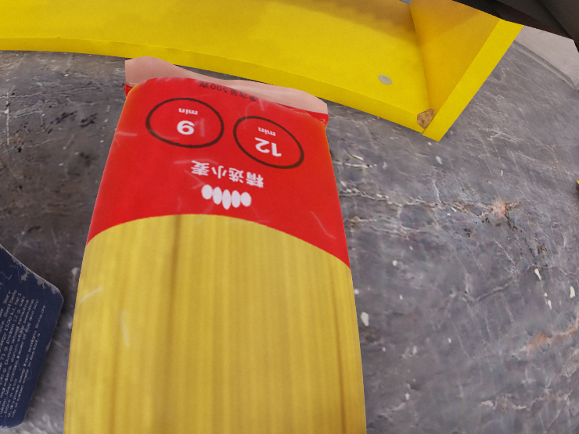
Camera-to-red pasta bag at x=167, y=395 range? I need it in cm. ~6.8 centimetres
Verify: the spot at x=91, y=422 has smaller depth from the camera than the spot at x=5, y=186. Yes
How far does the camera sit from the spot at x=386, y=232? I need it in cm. ~20.1 centimetres
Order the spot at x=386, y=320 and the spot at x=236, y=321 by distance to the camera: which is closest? The spot at x=236, y=321
